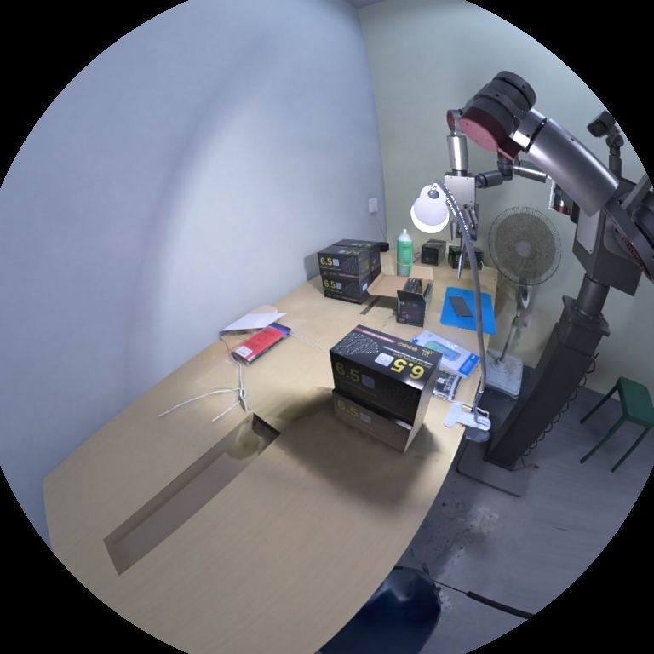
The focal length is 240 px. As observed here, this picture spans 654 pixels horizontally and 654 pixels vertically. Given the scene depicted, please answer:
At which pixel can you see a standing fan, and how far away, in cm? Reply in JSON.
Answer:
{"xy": [530, 255], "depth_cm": 85.5}

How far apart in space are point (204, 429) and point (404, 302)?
2.213 feet

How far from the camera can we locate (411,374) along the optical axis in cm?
34.7

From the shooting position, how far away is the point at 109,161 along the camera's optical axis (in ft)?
1.18

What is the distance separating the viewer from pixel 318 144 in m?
0.93

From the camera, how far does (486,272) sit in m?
1.05

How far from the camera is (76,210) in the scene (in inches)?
13.35

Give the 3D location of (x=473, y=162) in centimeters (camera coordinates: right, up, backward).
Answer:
(86.8, 97.4, -103.1)

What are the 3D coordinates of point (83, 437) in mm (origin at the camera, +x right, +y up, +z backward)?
(-794, -360, -454)

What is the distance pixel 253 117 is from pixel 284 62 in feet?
1.25

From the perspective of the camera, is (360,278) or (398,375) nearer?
(398,375)

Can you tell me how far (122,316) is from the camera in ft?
1.77

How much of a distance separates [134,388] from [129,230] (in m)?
0.49

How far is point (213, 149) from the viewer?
59.6 cm

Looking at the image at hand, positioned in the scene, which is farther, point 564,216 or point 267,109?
point 564,216

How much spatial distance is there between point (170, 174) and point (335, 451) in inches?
33.84

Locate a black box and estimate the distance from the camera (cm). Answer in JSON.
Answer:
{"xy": [409, 374], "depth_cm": 34.8}

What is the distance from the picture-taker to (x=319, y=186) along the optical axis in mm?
1037

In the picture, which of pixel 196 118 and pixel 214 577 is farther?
pixel 196 118
